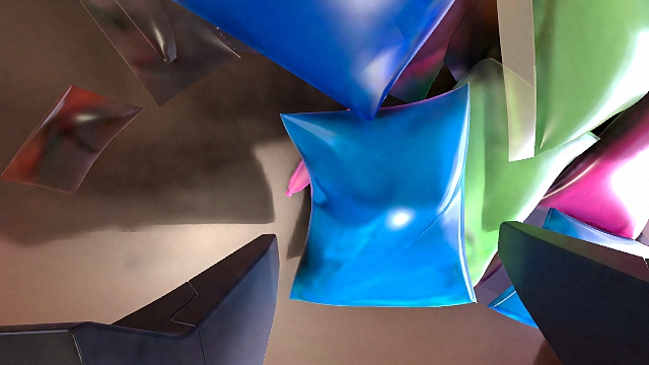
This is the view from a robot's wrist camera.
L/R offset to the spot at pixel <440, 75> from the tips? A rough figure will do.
Close to 2 cm to the right.
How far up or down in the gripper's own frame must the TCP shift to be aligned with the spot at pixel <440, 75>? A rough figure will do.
It's 5 cm up in the gripper's frame.
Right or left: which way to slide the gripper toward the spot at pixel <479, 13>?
I'd say right.
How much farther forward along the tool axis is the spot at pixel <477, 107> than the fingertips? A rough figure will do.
About 1 cm.
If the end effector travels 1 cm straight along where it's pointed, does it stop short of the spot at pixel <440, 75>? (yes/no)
yes
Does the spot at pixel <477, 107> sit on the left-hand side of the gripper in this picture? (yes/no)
no
